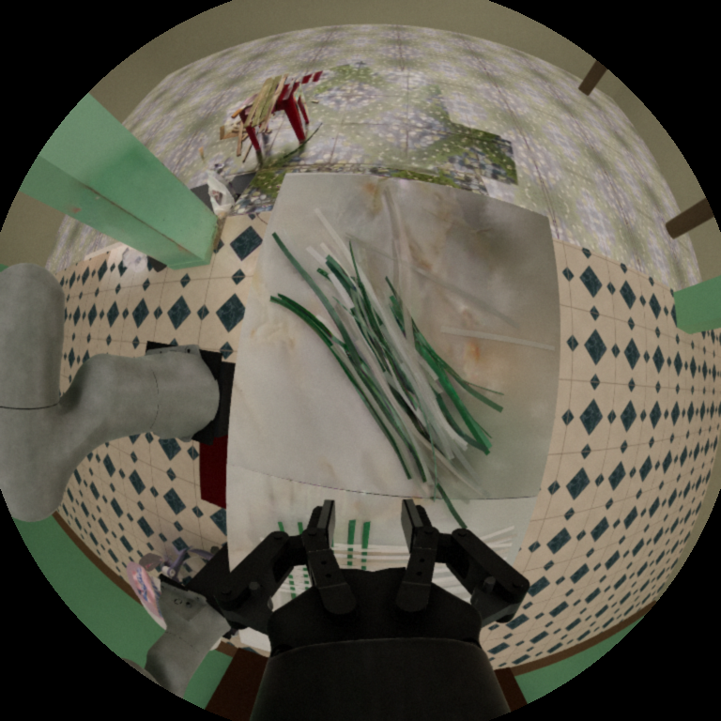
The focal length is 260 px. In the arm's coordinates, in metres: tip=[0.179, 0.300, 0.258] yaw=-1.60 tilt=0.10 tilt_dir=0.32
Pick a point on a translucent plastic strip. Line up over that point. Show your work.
Translucent plastic strip: pixel (345, 360)
Going straight down, the gripper lands at: (369, 439)
Gap right in the picture ≈ -0.036 m
Gap up in the picture ≈ 0.127 m
Picture right, in the arm's axes = (cos(yaw), sin(yaw)) = (cos(-1.60), sin(-1.60)) = (-0.029, -1.000)
Picture up, in the arm's axes = (-sin(yaw), cos(yaw)) = (1.000, -0.029)
Move = gap right × picture right + gap up × picture up = -0.036 × (-0.029, -1.000) + 0.127 × (1.000, -0.029) = (0.128, 0.032) m
New position = tip + move = (0.179, 0.300) + (0.128, 0.032) = (0.307, 0.332) m
Distance to move = √(0.128² + 0.032²) = 0.132 m
Already lined up (within 0.02 m)? 0.132 ≥ 0.02, so no
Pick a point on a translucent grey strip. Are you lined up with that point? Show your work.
Translucent grey strip: pixel (461, 472)
Going straight down, the gripper lands at: (369, 439)
Gap right in the picture ≈ 0.152 m
Gap up in the picture ≈ -0.059 m
Picture right, in the arm's axes = (cos(yaw), sin(yaw)) = (cos(-1.60), sin(-1.60)) = (-0.029, -1.000)
Picture up, in the arm's axes = (-sin(yaw), cos(yaw)) = (1.000, -0.029)
Move = gap right × picture right + gap up × picture up = 0.152 × (-0.029, -1.000) + (-0.059) × (1.000, -0.029) = (-0.063, -0.150) m
New position = tip + move = (0.179, 0.300) + (-0.063, -0.150) = (0.116, 0.150) m
Distance to move = √((-0.063)² + (-0.150)²) = 0.163 m
Lined up (within 0.02 m)? 0.163 ≥ 0.02, so no
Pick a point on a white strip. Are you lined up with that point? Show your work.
White strip: pixel (513, 340)
Going straight down, the gripper lands at: (369, 439)
Gap right in the picture ≈ 0.257 m
Gap up in the picture ≈ 0.163 m
Picture right, in the arm's axes = (cos(yaw), sin(yaw)) = (cos(-1.60), sin(-1.60)) = (-0.029, -1.000)
Picture up, in the arm's axes = (-sin(yaw), cos(yaw)) = (1.000, -0.029)
Move = gap right × picture right + gap up × picture up = 0.257 × (-0.029, -1.000) + 0.163 × (1.000, -0.029) = (0.156, -0.262) m
New position = tip + move = (0.179, 0.300) + (0.156, -0.262) = (0.335, 0.038) m
Distance to move = √(0.156² + (-0.262)²) = 0.305 m
Lined up (within 0.02 m)? 0.305 ≥ 0.02, so no
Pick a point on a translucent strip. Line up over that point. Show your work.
Translucent strip: pixel (403, 307)
Going straight down, the gripper lands at: (369, 439)
Gap right in the picture ≈ 0.052 m
Gap up in the picture ≈ 0.208 m
Picture right, in the arm's axes = (cos(yaw), sin(yaw)) = (cos(-1.60), sin(-1.60)) = (-0.029, -1.000)
Picture up, in the arm's axes = (-sin(yaw), cos(yaw)) = (1.000, -0.029)
Move = gap right × picture right + gap up × picture up = 0.052 × (-0.029, -1.000) + 0.208 × (1.000, -0.029) = (0.206, -0.058) m
New position = tip + move = (0.179, 0.300) + (0.206, -0.058) = (0.385, 0.242) m
Distance to move = √(0.206² + (-0.058)²) = 0.214 m
Already lined up (within 0.02 m)? 0.214 ≥ 0.02, so no
